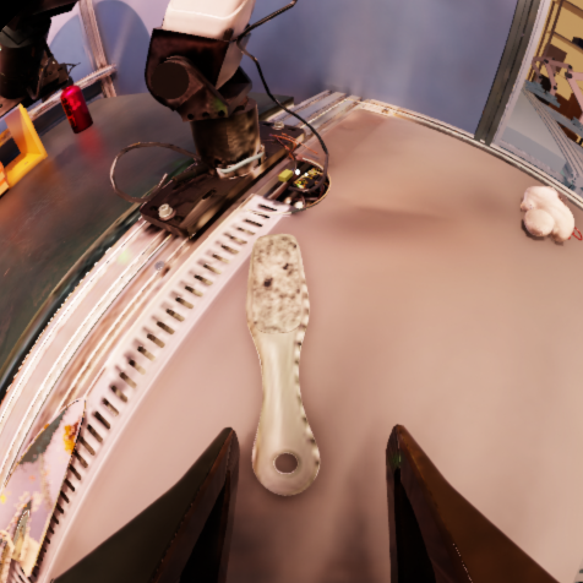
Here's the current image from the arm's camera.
Question: Let me know the depth of the red spray bottle located at [75, 103].
Options: 7.2 in | 15.3 in
Answer: 15.3 in

Question: Is the yellow shelf located at [23, 164] at less than 40 in from the camera?
Options: No | Yes
Answer: Yes

Question: Determine whether the spot at [265, 154] is positioned at a distance of less than 4.4 in from the camera.
Options: No | Yes
Answer: No

Question: How far does the spot at [417, 267] lie from the point of view of this shot?
Options: 4.0 in | 8.1 in
Answer: 8.1 in

Question: Depth to the white plush toy located at [537, 199], please.
Options: 5.3 in | 9.1 in | 3.1 in
Answer: 9.1 in

Question: Which of the two, the spot at [414, 214] or the grey paddle-shaped brush located at [267, 320], is further from the camera?
Options: the grey paddle-shaped brush located at [267, 320] | the spot at [414, 214]
Answer: the spot at [414, 214]

Question: How far is the spot at [176, 421] from me, looking through this camera?
Options: 2.6 in | 5.8 in | 1.7 in | 3.9 in
Answer: 5.8 in

Question: Find the depth of the spot at [478, 87].
Options: 25.5 in | 12.0 in
Answer: 12.0 in

